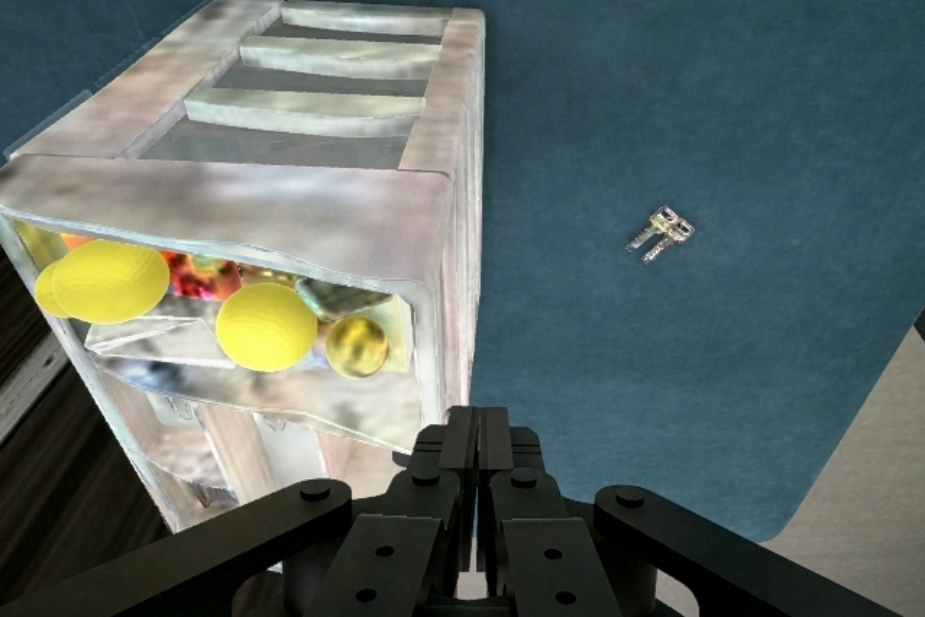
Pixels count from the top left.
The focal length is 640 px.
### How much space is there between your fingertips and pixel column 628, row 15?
30.2 centimetres

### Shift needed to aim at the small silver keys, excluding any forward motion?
right: 13.3 centimetres / up: 2.4 centimetres

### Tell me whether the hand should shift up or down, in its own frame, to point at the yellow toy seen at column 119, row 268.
up

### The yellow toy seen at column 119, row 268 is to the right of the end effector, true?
no

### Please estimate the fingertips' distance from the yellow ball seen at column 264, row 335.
9.8 centimetres

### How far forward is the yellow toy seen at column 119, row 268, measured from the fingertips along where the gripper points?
6.3 centimetres

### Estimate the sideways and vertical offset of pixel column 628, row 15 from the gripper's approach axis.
right: 8.2 centimetres / up: 15.4 centimetres

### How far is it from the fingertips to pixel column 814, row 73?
35.1 centimetres

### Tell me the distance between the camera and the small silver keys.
46.2 centimetres

